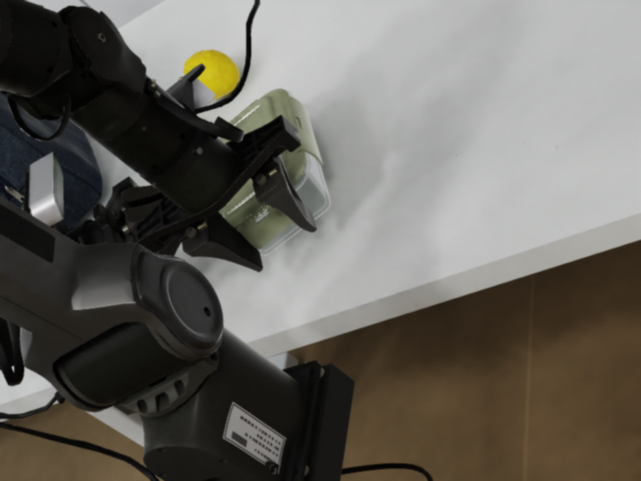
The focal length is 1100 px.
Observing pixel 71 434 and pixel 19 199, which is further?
pixel 71 434

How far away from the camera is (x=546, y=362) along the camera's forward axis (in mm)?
1640

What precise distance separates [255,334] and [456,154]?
20.9 centimetres

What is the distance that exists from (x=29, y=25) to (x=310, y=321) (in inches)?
12.06

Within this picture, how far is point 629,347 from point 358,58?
2.477ft

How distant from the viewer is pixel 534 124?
2.598ft

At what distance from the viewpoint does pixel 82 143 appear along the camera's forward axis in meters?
1.25

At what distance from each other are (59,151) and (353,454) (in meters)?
0.84

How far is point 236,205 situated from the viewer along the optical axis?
0.88 m

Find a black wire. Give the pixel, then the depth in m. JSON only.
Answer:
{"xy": [390, 465], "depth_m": 0.996}

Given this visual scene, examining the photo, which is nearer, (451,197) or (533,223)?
(533,223)

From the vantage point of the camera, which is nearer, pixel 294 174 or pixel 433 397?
pixel 294 174

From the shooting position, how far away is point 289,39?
111.2cm

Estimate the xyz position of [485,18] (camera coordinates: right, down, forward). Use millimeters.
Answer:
(136, -182, 907)

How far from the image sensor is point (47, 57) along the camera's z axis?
670 millimetres

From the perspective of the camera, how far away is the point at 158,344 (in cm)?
61.1

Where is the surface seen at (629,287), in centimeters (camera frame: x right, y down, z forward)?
(45.4, 6.9, 161.8)

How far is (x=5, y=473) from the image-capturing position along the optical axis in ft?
8.09
